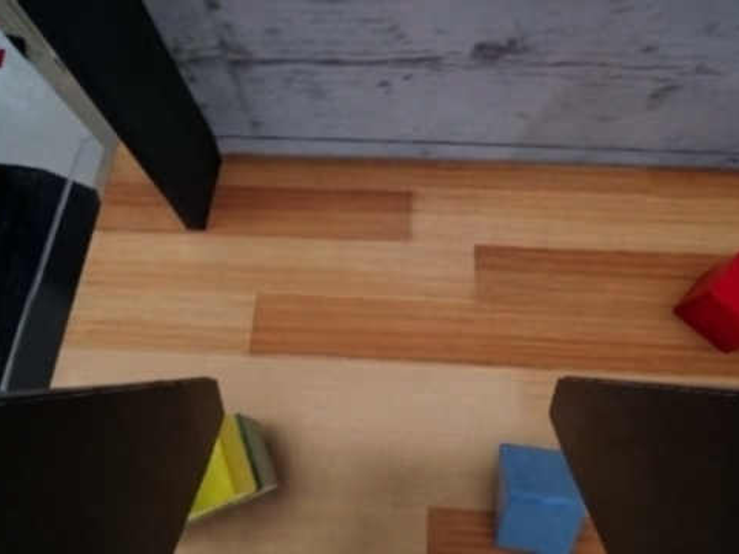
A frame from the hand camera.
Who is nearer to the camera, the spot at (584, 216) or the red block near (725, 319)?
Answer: The red block near (725, 319)
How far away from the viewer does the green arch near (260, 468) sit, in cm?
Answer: 19.1 cm
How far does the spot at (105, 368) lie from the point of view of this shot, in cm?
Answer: 23.1 cm
